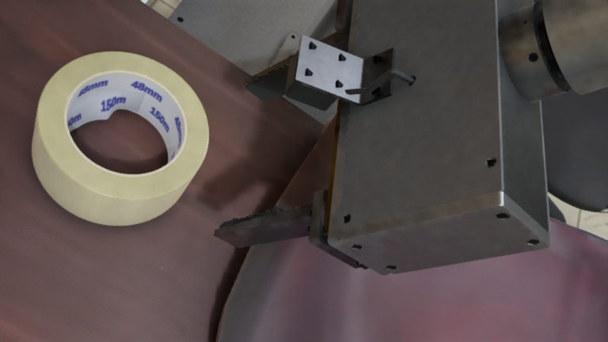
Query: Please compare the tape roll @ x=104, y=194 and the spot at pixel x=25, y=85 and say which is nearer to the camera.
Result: The tape roll @ x=104, y=194 is the nearer one.
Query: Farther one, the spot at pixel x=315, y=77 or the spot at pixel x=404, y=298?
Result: The spot at pixel x=404, y=298, it's more distant.
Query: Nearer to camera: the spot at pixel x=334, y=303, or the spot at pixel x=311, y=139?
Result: The spot at pixel x=334, y=303 is the nearer one.
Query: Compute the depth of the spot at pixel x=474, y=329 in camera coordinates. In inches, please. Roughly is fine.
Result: Around 18 in.
